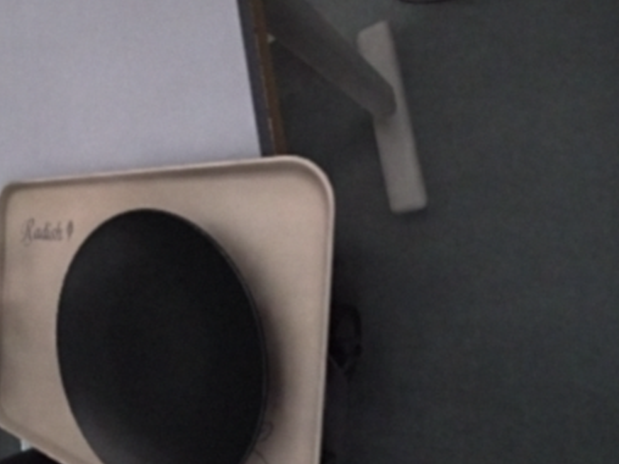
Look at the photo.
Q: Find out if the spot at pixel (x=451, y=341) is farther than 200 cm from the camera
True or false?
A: false
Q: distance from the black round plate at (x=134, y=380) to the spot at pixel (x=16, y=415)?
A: 20.4 cm
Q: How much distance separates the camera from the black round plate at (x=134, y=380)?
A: 32.0 cm
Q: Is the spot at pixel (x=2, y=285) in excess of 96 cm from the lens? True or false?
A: false
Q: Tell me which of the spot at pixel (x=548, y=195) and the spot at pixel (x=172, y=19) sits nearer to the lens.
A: the spot at pixel (x=172, y=19)
